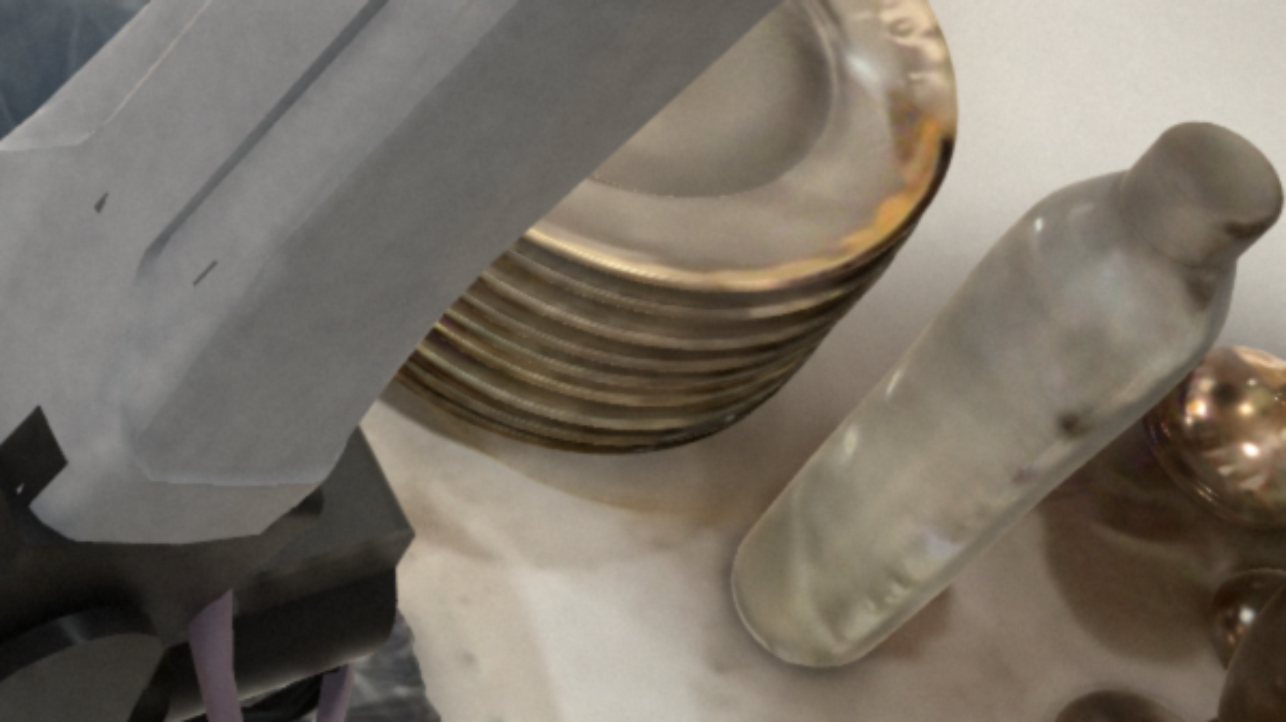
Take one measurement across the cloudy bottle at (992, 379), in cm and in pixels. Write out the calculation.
Real span ≈ 7.5 cm
Edge pixels: (933, 320), (1079, 466)
Span in pixels = √((1079 − 933)² + (466 − 320)²) = 206 px
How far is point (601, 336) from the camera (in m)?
0.645
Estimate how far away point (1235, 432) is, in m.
0.842
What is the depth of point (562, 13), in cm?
18.6
